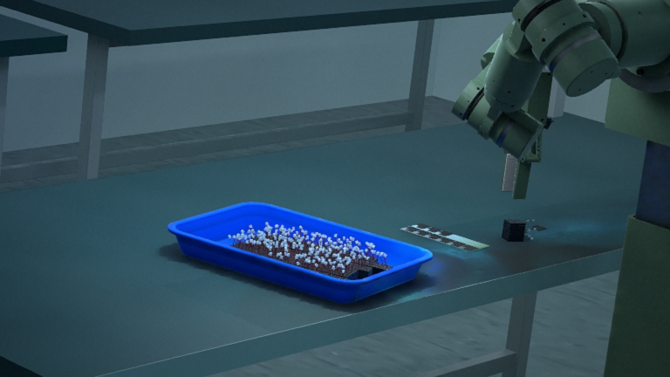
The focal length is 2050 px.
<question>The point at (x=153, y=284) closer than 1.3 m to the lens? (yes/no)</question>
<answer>no</answer>
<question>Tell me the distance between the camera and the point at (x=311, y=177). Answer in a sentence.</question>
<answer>The distance between the lens and the point at (x=311, y=177) is 3.82 m.</answer>
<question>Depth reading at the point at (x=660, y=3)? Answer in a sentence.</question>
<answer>From the lens, the point at (x=660, y=3) is about 3.06 m away.</answer>
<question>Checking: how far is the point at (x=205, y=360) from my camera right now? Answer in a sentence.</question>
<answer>From where the picture was taken, the point at (x=205, y=360) is about 2.84 m away.</answer>
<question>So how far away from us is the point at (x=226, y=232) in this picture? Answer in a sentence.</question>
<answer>The photo places the point at (x=226, y=232) at a depth of 3.37 m.</answer>
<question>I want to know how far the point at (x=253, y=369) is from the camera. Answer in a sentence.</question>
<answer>The point at (x=253, y=369) has a depth from the camera of 4.95 m.</answer>
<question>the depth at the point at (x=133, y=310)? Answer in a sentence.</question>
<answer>The estimated depth of the point at (x=133, y=310) from the camera is 2.97 m.</answer>
